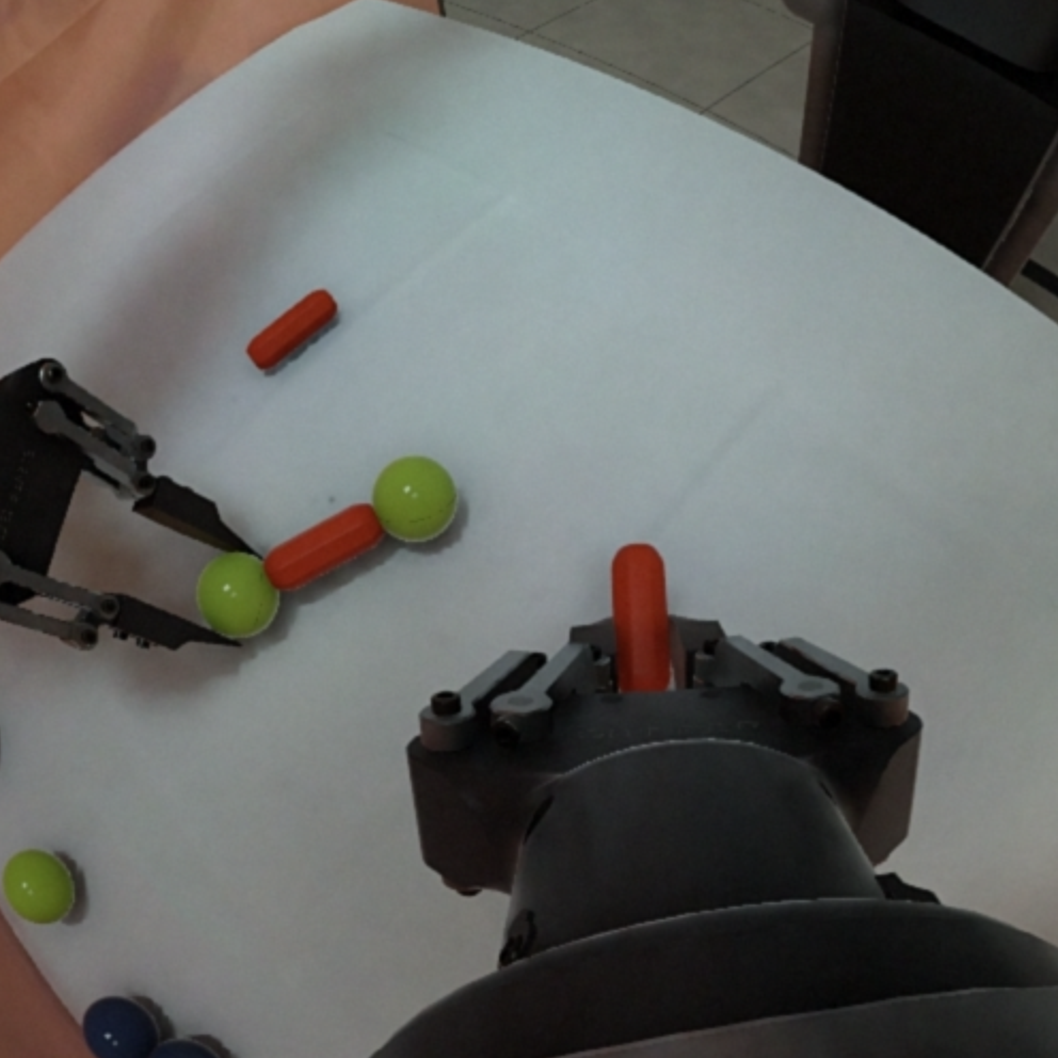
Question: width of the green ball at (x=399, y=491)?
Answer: approx. 3.4cm

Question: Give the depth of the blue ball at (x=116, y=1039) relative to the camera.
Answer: approx. 16.2cm

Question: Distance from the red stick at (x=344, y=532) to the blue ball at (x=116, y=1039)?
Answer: approx. 23.6cm

